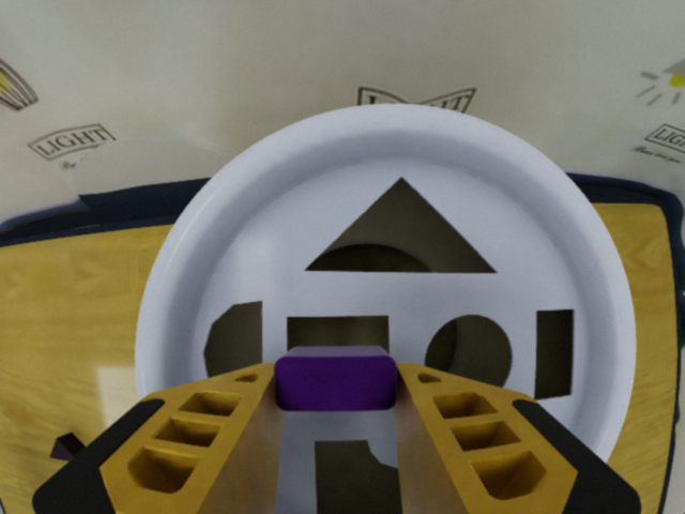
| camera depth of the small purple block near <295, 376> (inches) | 3.1 |
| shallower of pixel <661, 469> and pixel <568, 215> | pixel <568, 215> |
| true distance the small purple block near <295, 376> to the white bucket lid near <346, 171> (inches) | 2.9 |
